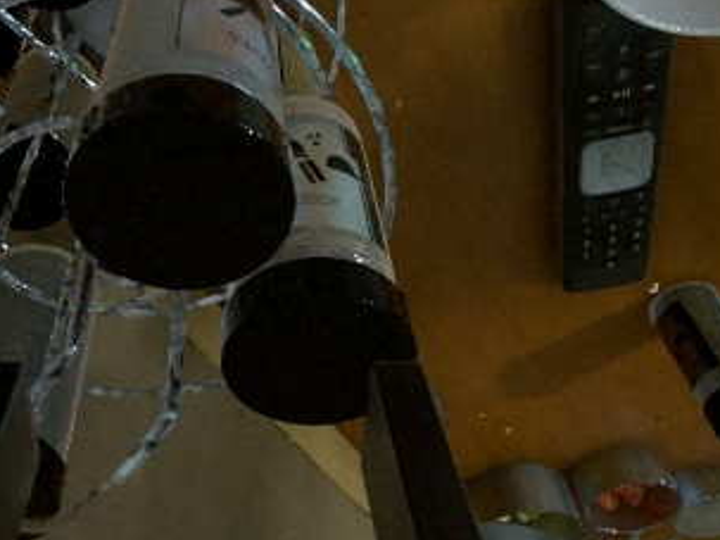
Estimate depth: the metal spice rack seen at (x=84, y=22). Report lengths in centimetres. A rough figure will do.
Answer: 33 cm
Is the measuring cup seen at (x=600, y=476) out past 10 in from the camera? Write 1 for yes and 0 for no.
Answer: 1
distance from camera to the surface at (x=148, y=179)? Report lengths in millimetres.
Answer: 134 mm
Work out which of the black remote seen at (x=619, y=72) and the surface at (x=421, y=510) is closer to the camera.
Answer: the surface at (x=421, y=510)
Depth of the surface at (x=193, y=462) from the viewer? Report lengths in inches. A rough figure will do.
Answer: 16 in
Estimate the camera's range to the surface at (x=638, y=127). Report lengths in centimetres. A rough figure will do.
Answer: 40 cm
